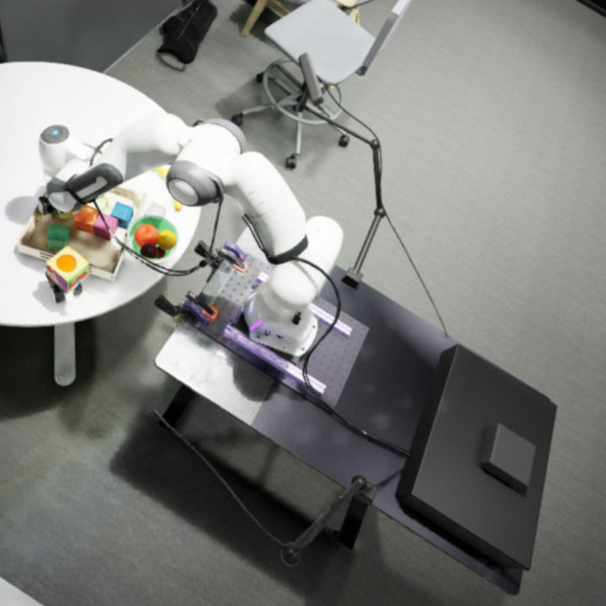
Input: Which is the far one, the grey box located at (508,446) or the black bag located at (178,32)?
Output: the black bag
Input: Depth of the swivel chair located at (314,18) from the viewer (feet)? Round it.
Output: 8 ft
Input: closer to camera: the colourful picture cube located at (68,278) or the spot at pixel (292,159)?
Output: the colourful picture cube located at (68,278)
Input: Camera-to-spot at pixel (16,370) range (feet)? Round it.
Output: 6 ft
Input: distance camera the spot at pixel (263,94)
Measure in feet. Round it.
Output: 10 ft
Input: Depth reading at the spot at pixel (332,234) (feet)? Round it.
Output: 4 ft
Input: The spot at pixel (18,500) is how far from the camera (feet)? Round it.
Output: 6 ft
